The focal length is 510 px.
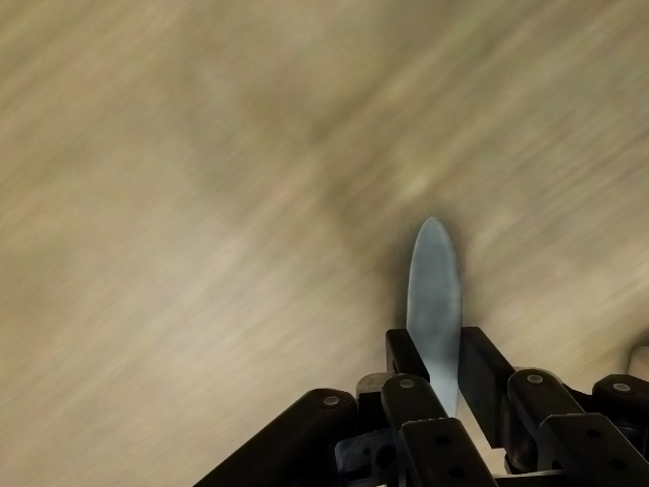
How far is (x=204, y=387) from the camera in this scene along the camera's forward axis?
0.188 m

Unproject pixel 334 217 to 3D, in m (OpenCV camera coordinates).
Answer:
(0.003, -0.008, 0.165)

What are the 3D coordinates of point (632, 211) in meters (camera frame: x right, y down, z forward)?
(0.104, -0.011, 0.165)

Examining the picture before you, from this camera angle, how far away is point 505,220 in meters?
0.166

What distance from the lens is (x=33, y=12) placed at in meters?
0.144

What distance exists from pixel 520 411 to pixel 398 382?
0.028 meters

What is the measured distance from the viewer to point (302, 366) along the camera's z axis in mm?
185

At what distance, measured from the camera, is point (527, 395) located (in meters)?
0.112

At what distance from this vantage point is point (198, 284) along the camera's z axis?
0.173m

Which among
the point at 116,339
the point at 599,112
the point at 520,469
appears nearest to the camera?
the point at 520,469

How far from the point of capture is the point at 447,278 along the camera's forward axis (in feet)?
0.507

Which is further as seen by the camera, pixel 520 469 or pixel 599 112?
pixel 599 112

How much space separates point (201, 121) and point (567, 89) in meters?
0.111

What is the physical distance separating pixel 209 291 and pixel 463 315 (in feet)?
0.294

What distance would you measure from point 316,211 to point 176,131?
4.9 cm

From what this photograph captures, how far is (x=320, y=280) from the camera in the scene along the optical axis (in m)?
0.173

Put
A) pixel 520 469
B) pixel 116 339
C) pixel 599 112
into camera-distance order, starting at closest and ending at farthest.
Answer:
pixel 520 469 → pixel 599 112 → pixel 116 339

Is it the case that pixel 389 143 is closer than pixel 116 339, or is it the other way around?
pixel 389 143

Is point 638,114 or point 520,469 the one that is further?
point 638,114

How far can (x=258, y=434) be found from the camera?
3.99 inches

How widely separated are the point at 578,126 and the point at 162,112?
12.7 cm

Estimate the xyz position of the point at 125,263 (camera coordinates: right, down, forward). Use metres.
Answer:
(-0.065, 0.007, 0.170)

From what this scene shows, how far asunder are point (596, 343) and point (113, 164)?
17.9 centimetres
